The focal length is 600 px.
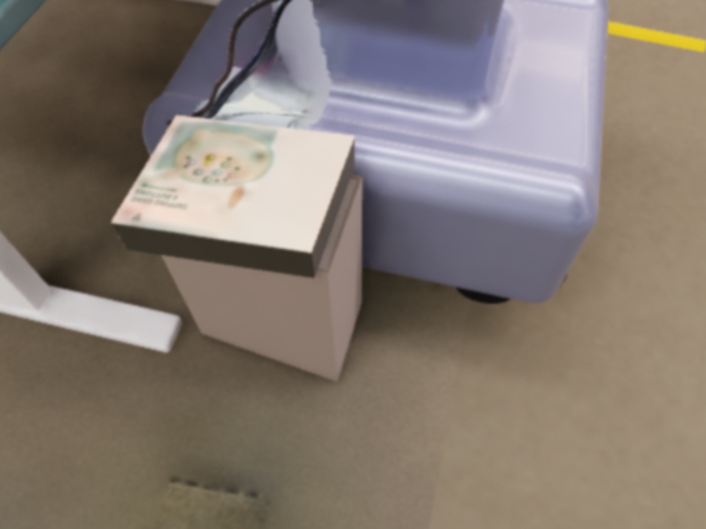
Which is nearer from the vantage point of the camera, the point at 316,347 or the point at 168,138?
the point at 168,138

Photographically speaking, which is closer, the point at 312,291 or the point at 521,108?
the point at 312,291

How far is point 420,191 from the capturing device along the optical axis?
0.874 m

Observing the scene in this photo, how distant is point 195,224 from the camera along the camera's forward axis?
0.739 metres

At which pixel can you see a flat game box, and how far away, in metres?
(264, 177), 0.778 metres

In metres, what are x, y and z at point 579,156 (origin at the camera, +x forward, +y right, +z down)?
(0.887, 0.337, -0.162)

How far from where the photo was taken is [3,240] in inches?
39.81

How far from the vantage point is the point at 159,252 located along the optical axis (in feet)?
2.567

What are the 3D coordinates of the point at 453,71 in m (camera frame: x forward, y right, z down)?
(0.879, 0.147, -0.284)

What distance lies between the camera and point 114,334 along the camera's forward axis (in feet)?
3.665

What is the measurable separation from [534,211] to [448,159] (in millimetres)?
143

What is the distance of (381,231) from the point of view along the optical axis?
970 mm

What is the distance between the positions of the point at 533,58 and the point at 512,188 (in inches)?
11.78

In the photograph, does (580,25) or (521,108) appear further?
(580,25)

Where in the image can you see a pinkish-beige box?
(230, 313)

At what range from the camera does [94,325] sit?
1.125 m

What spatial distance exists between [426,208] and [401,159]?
83 millimetres

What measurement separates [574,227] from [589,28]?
0.423m

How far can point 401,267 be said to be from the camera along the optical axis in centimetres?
104.6
